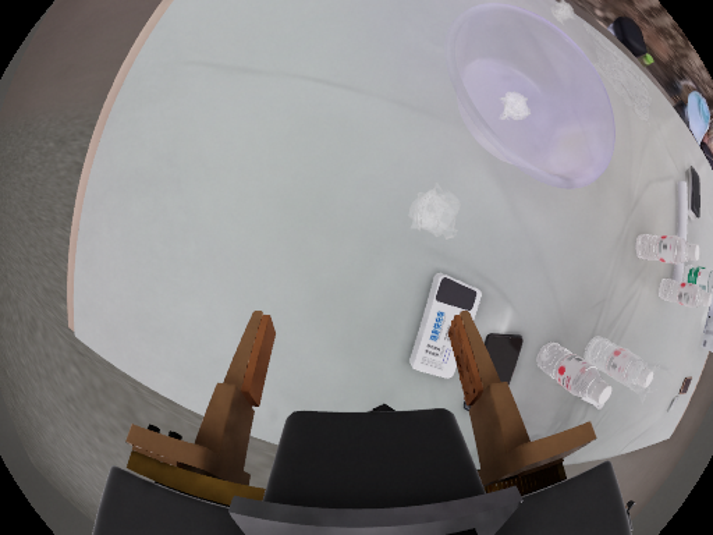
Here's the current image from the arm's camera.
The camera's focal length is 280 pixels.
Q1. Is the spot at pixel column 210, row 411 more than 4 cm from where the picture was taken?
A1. Yes

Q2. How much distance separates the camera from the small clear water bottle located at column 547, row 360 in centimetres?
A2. About 39.8 cm

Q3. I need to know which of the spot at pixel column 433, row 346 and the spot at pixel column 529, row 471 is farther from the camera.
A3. The spot at pixel column 433, row 346

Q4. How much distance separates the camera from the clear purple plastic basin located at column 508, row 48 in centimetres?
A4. About 32.7 cm

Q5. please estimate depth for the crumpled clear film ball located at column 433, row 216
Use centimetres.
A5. About 35.7 cm

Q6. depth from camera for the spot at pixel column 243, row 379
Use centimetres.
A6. About 8.0 cm

